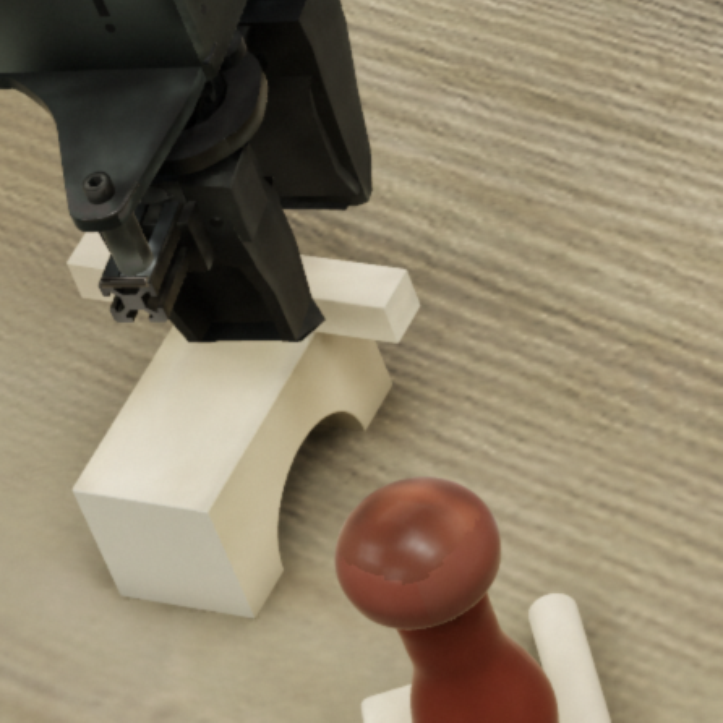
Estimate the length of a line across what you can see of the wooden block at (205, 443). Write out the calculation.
True size ≈ 3.4 cm
Endpoints: (128, 398), (283, 489)
Size in pixels = √((283 - 128)² + (489 - 398)²) = 180 px
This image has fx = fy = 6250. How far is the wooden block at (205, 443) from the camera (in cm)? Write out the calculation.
Depth = focal length · true size / size in pixels = 6250 · 3.4 / 180 = 118.1 cm
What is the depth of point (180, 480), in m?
1.13
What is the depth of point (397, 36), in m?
1.25
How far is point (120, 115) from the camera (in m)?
1.09
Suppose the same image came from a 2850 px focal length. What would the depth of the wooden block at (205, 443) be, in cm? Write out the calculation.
Depth = focal length · true size / size in pixels = 2850 · 3.4 / 180 = 53.8 cm
